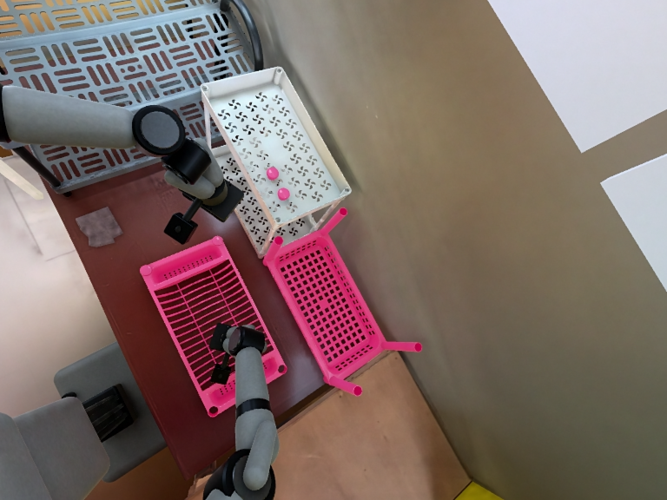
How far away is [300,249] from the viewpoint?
41.69 inches

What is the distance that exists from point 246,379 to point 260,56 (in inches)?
29.53

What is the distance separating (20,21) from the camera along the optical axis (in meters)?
0.72

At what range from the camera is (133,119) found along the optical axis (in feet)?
1.38

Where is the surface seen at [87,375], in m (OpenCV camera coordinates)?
(-0.951, 0.485, 1.276)

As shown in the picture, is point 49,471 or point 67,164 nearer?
point 49,471

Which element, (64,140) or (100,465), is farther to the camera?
(100,465)

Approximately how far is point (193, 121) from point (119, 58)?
0.27 meters

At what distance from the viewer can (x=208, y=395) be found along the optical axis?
33.71 inches

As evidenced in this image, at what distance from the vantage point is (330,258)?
1.10 meters

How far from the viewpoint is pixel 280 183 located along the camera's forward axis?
81.2cm

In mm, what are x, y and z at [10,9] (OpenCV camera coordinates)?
(-706, -525, 723)

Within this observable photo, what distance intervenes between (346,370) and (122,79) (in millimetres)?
946

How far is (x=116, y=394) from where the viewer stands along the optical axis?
122.2 centimetres

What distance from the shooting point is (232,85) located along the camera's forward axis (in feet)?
2.65

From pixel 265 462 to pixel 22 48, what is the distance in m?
0.95

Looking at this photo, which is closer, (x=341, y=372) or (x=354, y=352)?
(x=341, y=372)
